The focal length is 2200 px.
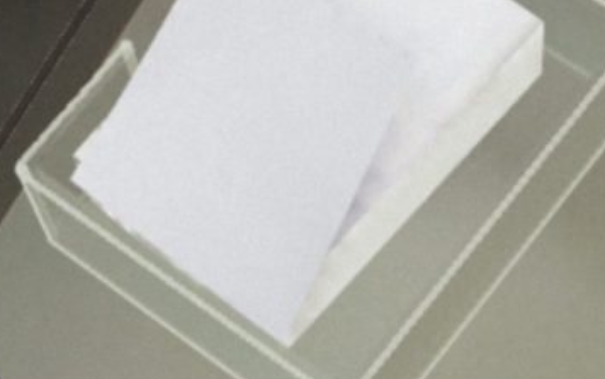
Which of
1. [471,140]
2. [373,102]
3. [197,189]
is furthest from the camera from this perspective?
[471,140]

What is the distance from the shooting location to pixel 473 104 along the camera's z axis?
483 millimetres

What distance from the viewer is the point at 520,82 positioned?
1.642 feet

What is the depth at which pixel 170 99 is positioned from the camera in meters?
0.463

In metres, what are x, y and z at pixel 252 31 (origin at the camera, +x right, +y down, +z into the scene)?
(-0.010, -0.032, 0.448)

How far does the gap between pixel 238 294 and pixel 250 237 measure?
0.045 feet

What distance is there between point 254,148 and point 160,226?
0.104 feet

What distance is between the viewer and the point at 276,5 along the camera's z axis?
443mm

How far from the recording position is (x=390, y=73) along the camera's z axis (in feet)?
1.410

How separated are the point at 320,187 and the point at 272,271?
2.3 cm

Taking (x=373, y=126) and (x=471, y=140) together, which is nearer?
(x=373, y=126)

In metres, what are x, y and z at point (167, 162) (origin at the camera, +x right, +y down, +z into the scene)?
(-0.029, -0.006, 0.467)

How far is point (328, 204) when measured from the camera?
0.446m

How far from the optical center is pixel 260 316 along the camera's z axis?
463mm

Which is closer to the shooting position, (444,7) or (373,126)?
(373,126)

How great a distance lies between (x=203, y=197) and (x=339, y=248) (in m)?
0.032

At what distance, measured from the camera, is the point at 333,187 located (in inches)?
17.50
